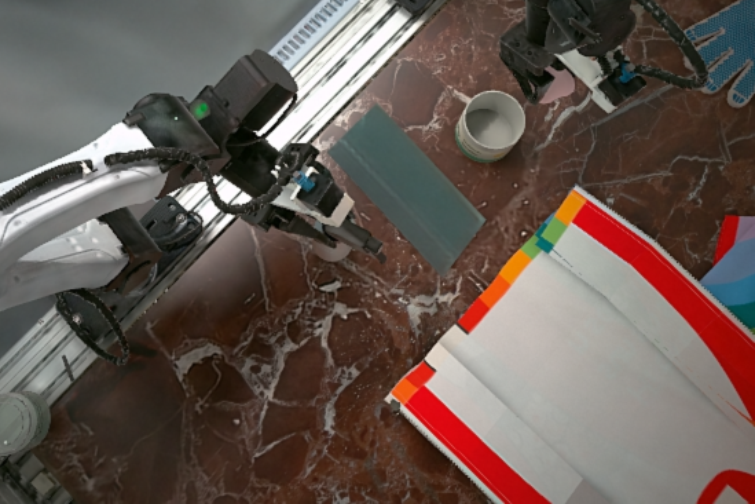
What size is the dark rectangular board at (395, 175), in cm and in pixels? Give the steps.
Physical span ≈ 21.8 cm
Endpoints: (352, 128), (464, 249)
Span in the image = √((464 − 352)² + (249 − 128)²) = 165 px
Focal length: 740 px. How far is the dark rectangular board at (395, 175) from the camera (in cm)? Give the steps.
Depth = focal length × physical span ÷ span in the image = 740 × 21.8 ÷ 165 = 97.8 cm
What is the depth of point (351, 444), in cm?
89.7
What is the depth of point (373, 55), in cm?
102.5
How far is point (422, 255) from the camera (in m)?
0.950
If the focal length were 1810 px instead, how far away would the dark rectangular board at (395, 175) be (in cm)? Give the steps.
Depth = focal length × physical span ÷ span in the image = 1810 × 21.8 ÷ 165 = 239.1 cm
